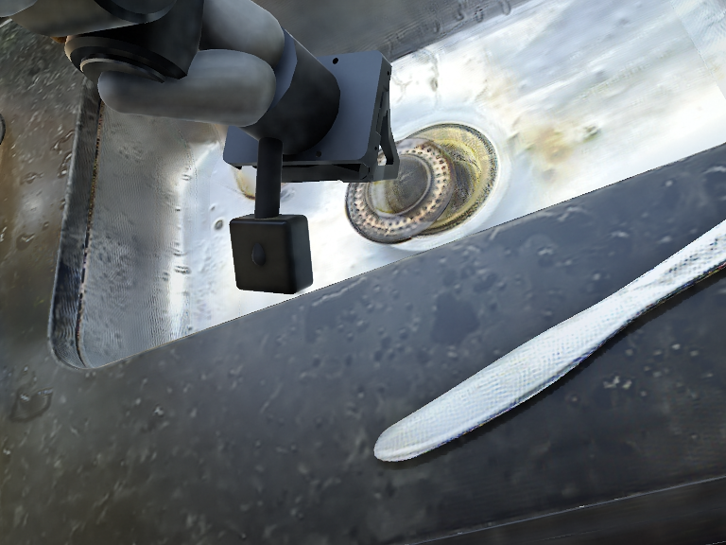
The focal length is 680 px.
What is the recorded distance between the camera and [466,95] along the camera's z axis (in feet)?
1.693

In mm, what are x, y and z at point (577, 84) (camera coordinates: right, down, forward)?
(150, -132, 474)

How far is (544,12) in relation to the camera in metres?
0.515

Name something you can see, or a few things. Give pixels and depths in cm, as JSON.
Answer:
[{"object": "sink drain strainer", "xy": [402, 219], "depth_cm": 48.8}, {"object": "table knife", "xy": [448, 415], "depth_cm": 27.1}]

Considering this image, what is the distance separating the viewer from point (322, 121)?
1.228ft

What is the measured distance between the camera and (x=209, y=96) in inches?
12.85

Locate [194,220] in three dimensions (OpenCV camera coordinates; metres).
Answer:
(-0.145, -0.044, 0.582)

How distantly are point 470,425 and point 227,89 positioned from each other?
0.638 feet

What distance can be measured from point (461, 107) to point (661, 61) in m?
0.140

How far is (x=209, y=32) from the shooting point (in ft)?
1.093

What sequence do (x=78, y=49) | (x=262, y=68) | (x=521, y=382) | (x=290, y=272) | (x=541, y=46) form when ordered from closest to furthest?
(x=521, y=382), (x=78, y=49), (x=262, y=68), (x=290, y=272), (x=541, y=46)

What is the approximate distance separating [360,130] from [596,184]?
0.165 m

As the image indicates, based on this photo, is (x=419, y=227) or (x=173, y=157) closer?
(x=419, y=227)

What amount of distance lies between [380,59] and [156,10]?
143mm

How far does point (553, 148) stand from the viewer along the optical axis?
46.1cm

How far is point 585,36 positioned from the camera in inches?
19.21

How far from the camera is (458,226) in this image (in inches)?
18.47

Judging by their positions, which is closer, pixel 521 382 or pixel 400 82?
pixel 521 382
